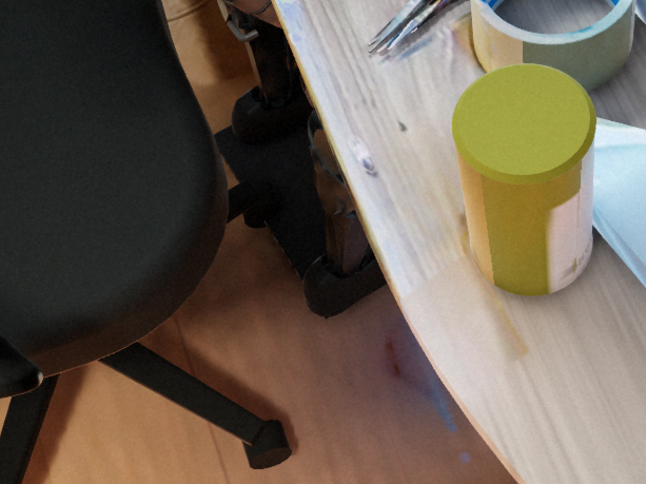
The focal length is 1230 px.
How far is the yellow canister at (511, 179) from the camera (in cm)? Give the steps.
Physical size ~ 6.2 cm
Opposite edges: (460, 179), (593, 179)
Apparent size = 593 - 460 = 133 px
Distance = focal length * physical size / apparent size = 1230 * 6.2 / 133 = 57.3 cm
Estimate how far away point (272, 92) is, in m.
1.53
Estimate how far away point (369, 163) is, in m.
0.69
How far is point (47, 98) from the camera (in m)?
1.05
